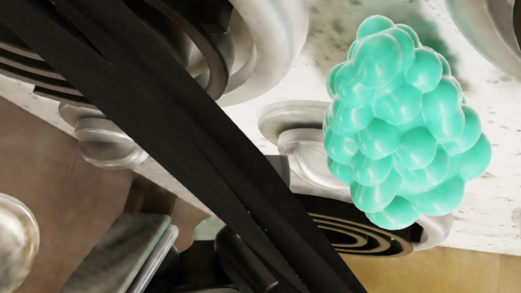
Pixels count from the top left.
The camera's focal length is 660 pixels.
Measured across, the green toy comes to 3.8 cm.
